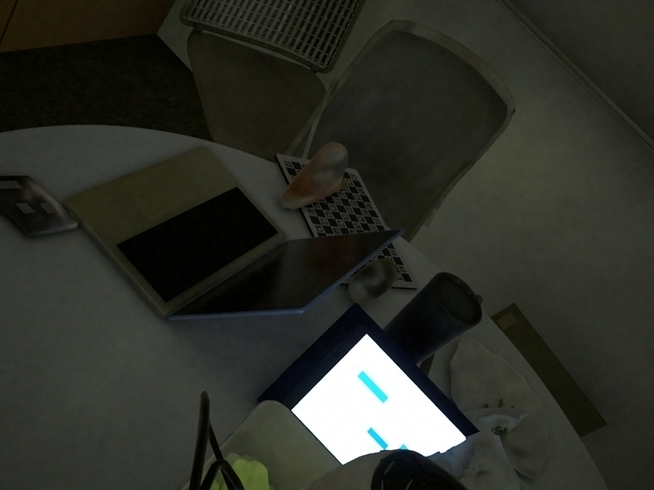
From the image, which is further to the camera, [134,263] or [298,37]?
[298,37]

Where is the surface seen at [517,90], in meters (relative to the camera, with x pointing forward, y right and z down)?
(2.194, 0.558, -0.454)

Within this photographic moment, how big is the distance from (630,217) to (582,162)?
0.211 metres

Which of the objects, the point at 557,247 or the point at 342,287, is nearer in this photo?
the point at 342,287

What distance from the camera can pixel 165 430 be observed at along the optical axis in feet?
2.965

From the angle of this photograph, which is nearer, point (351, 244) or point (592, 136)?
point (351, 244)

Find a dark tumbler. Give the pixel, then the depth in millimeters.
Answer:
[426,332], 1058 millimeters

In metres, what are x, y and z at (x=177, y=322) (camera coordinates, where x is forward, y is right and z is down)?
(1.018, -0.203, 0.106)

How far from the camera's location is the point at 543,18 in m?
2.078

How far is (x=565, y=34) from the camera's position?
2.066m

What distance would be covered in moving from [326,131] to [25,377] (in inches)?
41.27

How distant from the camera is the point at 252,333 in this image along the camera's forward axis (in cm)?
108.6

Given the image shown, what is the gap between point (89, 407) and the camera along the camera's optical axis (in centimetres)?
86.5

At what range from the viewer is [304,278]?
100.9 cm

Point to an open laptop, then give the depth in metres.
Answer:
(202, 215), 1.158 metres

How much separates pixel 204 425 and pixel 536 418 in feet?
3.615

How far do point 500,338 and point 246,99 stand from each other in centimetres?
92.8

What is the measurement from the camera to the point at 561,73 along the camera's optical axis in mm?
2117

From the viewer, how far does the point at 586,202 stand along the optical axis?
221.2cm
